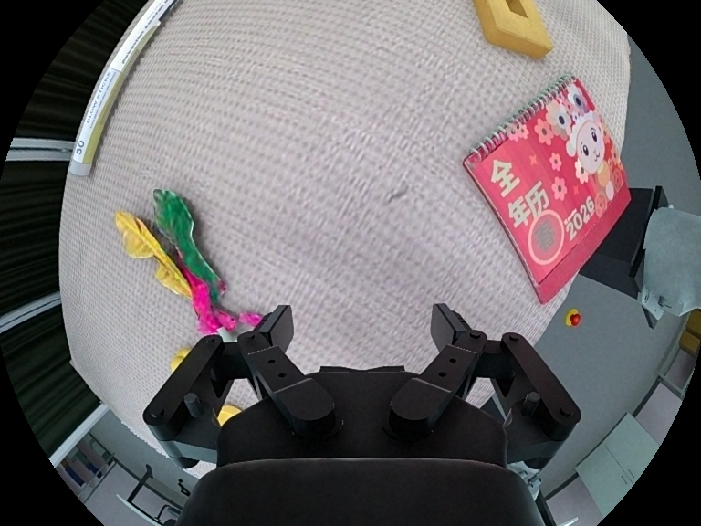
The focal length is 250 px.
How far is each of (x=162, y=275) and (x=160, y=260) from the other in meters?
0.021

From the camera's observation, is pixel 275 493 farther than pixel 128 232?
No

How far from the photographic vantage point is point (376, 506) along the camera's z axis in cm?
1.8

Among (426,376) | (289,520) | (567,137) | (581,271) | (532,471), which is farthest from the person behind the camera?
(581,271)

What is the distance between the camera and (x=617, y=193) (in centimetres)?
16.6

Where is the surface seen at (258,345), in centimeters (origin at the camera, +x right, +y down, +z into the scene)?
(-3.9, 3.5, 9.5)

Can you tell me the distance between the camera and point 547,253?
0.188m

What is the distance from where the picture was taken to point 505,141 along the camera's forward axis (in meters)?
0.169

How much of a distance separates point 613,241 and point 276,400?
473 millimetres

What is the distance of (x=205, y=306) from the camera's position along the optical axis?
0.696 feet

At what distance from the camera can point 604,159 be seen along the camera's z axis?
0.157 metres

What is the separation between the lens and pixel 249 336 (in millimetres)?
100

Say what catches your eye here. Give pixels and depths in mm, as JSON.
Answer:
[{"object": "red calendar", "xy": [541, 172], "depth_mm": 172}, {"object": "yellow sponge block", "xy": [512, 33], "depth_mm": 124}, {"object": "long silver tube", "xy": [93, 148], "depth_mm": 182}, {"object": "colourful feather shuttlecock", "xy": [180, 220], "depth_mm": 194}]

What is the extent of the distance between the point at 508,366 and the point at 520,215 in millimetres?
153

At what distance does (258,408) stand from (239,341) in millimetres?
42

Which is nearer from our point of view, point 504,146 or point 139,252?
point 504,146

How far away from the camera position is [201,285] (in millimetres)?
212

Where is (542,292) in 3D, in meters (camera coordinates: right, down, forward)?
(0.197, 0.030, 0.200)
